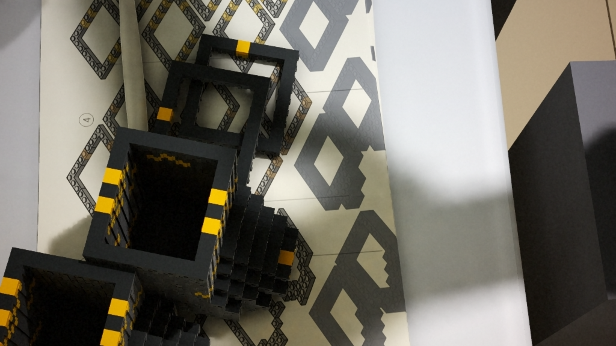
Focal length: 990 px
Which is the more faraway one, point <30, 15> or point <154, 289>? Tell me briefly. -> Probably point <30, 15>.
Find which of point <174, 152> and point <562, 67> lies farther from the camera. Tell me briefly. -> Point <562, 67> is the farther one.
I'm trying to figure out if point <521, 252> or point <470, 335> is closer to the camera. Which? Tell me briefly. -> Point <470, 335>.
